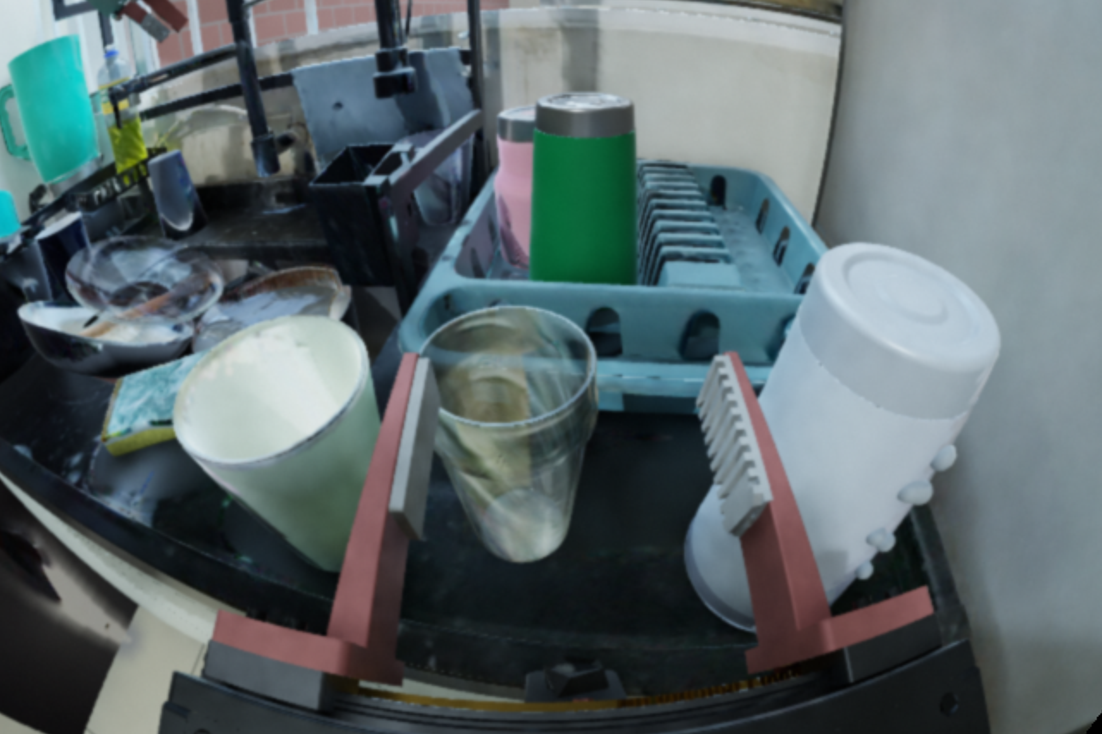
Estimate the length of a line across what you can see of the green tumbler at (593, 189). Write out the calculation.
Real size ≈ 7.6 cm
Edge pixels: (531, 189), (637, 189)
Size in the image = 637 − 531 = 106 px
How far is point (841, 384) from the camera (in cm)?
11.6
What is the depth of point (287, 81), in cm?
52.1
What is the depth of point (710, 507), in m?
0.195
